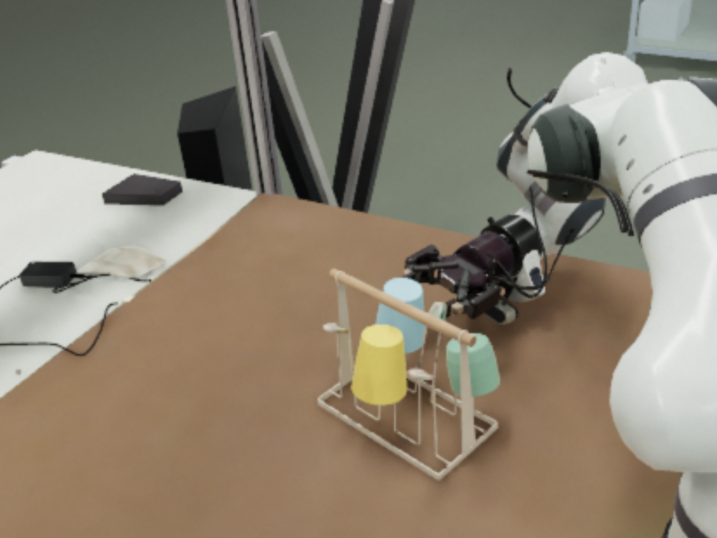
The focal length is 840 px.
[request] How far is the white wire cup rack at (342, 280) from where the picture was taken?
[reply] roughly 1.12 m
[request] How far from the camera would you say the black rectangular block at (158, 196) is?
[reply] roughly 1.74 m
[request] depth of the yellow cup at (379, 365)
[reply] roughly 1.05 m
[request] Given the plastic bag at (144, 259) and pixel (306, 400), return the one closer to the camera.
[reply] pixel (306, 400)
[request] What's the length of the vector from the yellow cup at (379, 365) to the white wire cup rack at (342, 280)?
[reply] roughly 0.13 m
[request] the depth at pixel (205, 358)?
[reply] roughly 1.31 m
[request] Checking: how far is pixel (290, 457) from my camera right now?
[reply] roughly 1.12 m
